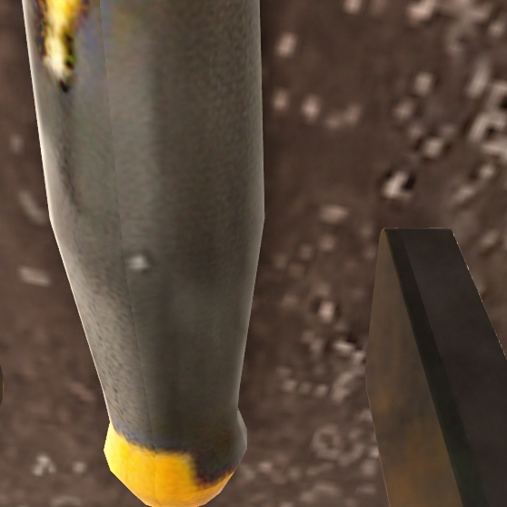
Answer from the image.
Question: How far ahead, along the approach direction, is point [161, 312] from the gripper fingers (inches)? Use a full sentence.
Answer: In the pointing direction, the distance still to close between the jaws and point [161, 312] is 0.2 inches.

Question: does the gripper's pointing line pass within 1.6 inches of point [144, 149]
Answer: yep

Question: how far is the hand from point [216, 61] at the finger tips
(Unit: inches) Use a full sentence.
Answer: The separation between the fingertips and point [216, 61] measures 1.0 inches.

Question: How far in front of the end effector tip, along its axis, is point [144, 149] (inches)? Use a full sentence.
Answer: Ignoring sideways offset, point [144, 149] is ahead of the fingertips along the tool axis by 0.2 inches.

